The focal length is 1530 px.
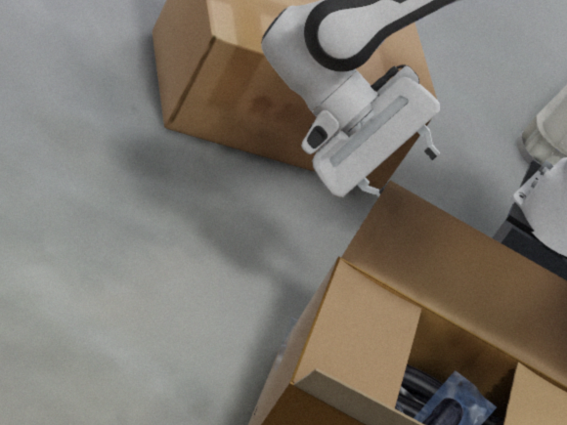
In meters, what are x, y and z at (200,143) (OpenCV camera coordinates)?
(-0.140, -0.117, 2.605)

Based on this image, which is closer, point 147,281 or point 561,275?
point 147,281

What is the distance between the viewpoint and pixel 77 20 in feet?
8.888

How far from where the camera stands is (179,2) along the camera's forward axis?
2664 millimetres

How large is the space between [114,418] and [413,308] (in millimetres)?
457

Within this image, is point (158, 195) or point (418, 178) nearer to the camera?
point (158, 195)

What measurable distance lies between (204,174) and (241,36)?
9.23 inches

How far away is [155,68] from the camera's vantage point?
8.884 feet

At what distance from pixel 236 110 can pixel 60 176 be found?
353 millimetres

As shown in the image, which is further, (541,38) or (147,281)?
(541,38)

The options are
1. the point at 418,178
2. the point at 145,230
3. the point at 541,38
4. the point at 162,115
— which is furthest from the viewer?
the point at 541,38

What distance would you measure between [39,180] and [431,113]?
2.008 feet

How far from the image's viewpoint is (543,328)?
7.279ft

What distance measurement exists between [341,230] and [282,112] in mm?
222

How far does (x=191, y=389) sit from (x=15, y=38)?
0.757m

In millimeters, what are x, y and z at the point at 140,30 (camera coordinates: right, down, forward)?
(-257, -326, 2774)

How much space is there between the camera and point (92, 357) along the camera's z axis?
6.950 ft

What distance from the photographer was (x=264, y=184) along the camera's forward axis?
2.601 meters

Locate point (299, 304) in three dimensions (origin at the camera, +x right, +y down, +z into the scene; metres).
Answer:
(0.025, 0.144, 2.407)

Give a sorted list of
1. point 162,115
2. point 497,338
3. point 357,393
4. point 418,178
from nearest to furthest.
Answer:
point 357,393, point 497,338, point 162,115, point 418,178

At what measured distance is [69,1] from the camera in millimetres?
2741

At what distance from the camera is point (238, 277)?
2386 mm

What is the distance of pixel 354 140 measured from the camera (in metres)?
2.194
